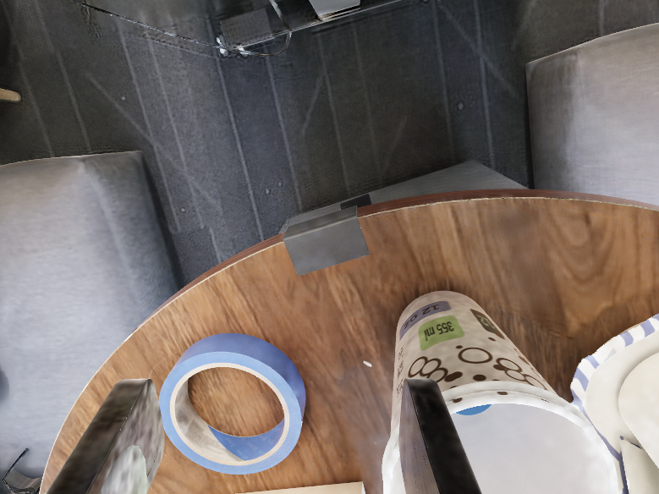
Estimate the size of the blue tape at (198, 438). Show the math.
True size ≈ 9.6 cm
Edges: (171, 372), (299, 436)
Apparent size = √((299 - 171)² + (436 - 372)²) = 143 px
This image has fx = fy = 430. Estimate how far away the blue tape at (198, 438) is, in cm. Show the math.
Distance = focal length · true size / apparent size = 430 · 9.6 / 143 = 28.9 cm
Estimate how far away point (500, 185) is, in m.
0.881
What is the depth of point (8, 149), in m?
1.381
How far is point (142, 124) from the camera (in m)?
1.316
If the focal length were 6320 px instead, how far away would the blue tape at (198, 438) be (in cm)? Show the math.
Distance = focal length · true size / apparent size = 6320 · 9.6 / 143 = 424.3 cm
